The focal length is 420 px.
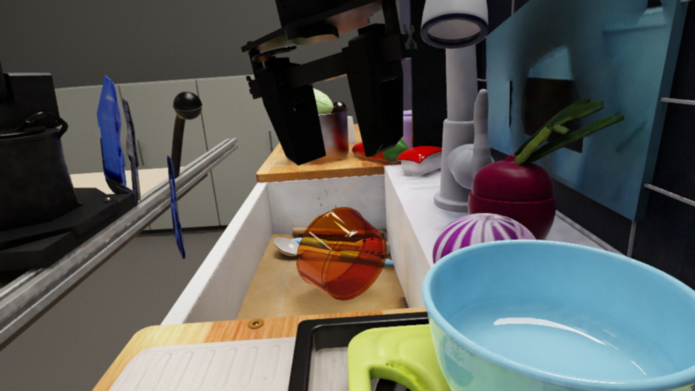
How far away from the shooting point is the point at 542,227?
0.843 feet

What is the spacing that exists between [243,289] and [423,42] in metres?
0.347

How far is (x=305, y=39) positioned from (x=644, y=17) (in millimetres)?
183

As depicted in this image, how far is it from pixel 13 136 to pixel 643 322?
1.319 feet

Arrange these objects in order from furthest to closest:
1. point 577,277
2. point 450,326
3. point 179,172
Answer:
point 179,172 > point 577,277 > point 450,326

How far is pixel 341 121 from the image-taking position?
0.582m

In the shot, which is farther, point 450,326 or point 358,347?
point 358,347

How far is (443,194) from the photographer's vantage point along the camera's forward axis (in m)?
0.376

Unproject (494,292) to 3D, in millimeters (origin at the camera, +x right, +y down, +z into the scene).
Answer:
(57, 38, 162)

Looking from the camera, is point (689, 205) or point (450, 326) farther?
point (689, 205)

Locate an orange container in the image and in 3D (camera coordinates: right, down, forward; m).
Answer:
(345, 268), at (-0.002, 0.066, 0.378)

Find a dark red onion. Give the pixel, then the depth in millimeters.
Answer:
(520,193), 251 millimeters

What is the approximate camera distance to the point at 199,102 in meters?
0.458

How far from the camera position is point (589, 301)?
0.152 m

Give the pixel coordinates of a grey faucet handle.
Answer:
(460, 168)

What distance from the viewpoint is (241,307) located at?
0.382m

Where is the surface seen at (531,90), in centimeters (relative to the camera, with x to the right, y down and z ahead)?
(16.0, -9.1, 36.5)

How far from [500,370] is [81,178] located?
721 millimetres

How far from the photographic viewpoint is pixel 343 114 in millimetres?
585

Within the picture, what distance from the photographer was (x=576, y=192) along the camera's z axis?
321 millimetres

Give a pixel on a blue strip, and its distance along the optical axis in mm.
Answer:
(108, 142), 399 mm
